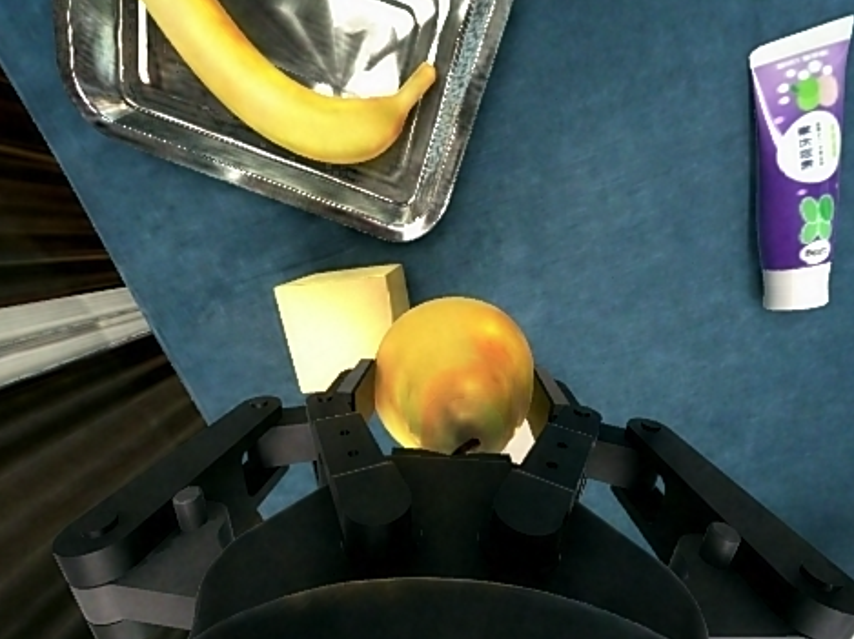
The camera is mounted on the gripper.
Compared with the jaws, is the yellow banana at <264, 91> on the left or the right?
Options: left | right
left
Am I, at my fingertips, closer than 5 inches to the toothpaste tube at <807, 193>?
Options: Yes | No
No
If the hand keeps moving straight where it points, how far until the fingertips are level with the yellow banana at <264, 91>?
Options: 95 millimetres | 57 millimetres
95 millimetres
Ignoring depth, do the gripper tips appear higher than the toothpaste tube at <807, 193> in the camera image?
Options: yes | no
no
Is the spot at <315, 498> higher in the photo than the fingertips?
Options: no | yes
no
